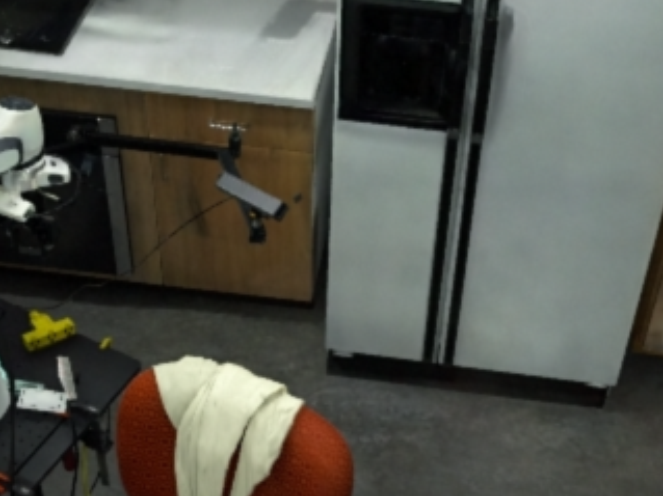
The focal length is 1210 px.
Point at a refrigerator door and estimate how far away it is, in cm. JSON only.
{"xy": [639, 21], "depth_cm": 268.9}
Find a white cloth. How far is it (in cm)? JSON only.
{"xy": [221, 418], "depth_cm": 226.3}
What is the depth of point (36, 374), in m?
2.568
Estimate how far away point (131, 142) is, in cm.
275.0
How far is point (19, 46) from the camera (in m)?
3.237
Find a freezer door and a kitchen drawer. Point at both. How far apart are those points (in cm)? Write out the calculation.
Freezer door: pixel (402, 11), depth ≈ 274.1 cm
Kitchen drawer: pixel (190, 123), depth ≈ 324.3 cm
Offset across the image ≈ 59.8 cm
Depth offset = 324.3 - 274.1 = 50.2 cm
Distance = √(offset across the image² + depth offset²) = √(59.8² + 50.2²) = 78.1 cm
